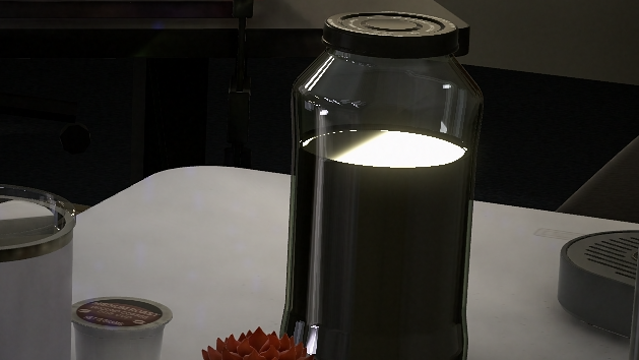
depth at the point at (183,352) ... 3.8 ft.
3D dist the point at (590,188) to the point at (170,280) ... 4.1 ft.
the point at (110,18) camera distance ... 5.7 ft.
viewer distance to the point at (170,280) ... 4.2 ft.
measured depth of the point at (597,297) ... 4.0 ft.
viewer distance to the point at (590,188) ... 8.1 ft.
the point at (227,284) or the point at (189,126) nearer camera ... The point at (227,284).
